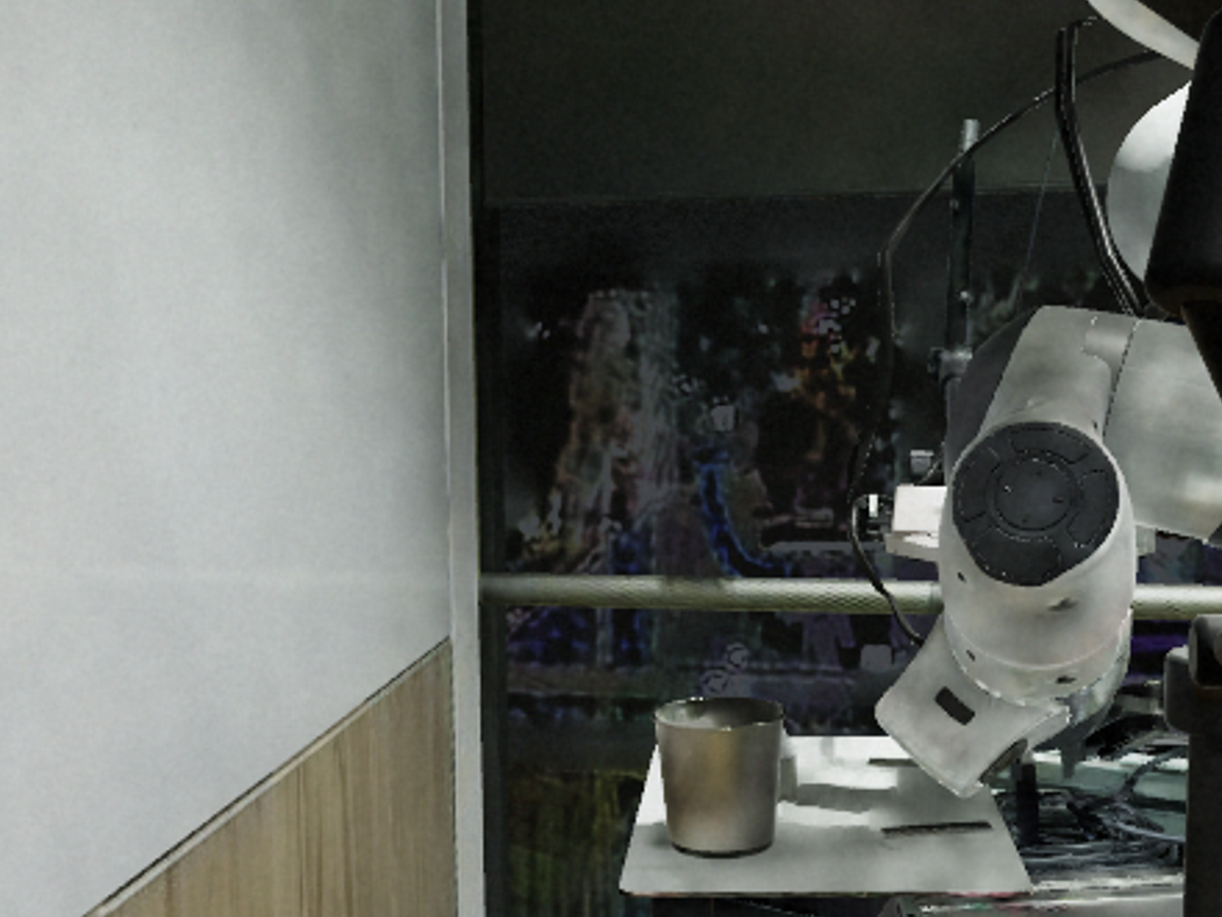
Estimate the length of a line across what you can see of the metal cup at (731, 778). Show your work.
Physical size: about 6.1 cm
Edges: (661, 778), (779, 778)
Size in pixels = 779 - 661 = 118 px
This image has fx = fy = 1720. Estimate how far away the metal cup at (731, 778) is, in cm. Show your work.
Distance = focal length * physical size / size in pixels = 1720 * 6.1 / 118 = 88.9 cm
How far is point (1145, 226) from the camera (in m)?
0.885
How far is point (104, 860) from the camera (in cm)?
100.1
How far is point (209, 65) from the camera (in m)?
1.141
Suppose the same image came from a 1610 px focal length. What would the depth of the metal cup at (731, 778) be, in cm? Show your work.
Distance = focal length * physical size / size in pixels = 1610 * 6.1 / 118 = 83.2 cm
